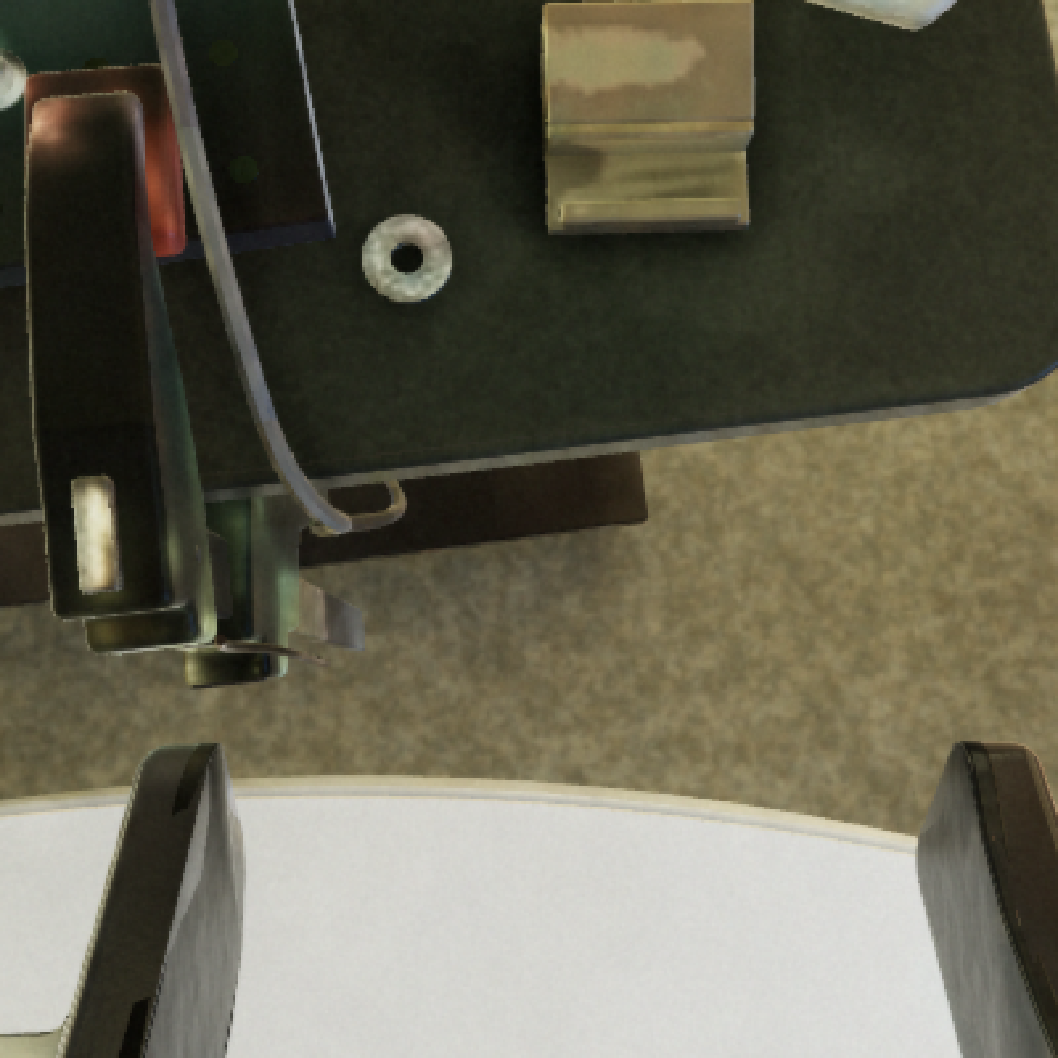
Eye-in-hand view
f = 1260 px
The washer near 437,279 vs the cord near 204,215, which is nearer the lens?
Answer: The cord.
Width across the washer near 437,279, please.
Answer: Roughly 1.9 centimeters.
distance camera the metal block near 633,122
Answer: Roughly 25.9 centimeters.
